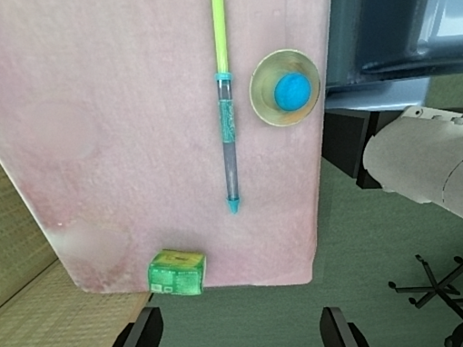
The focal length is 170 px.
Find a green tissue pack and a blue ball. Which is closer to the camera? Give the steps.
Green tissue pack: at (189, 275), depth ≈ 41.7 cm
Blue ball: at (296, 84), depth ≈ 26.6 cm
Compare the depths: 26.6 < 41.7
Answer: blue ball
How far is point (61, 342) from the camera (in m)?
0.442
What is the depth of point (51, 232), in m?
0.440
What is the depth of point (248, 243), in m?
0.462
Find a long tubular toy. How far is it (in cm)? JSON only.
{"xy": [231, 144], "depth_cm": 33.4}
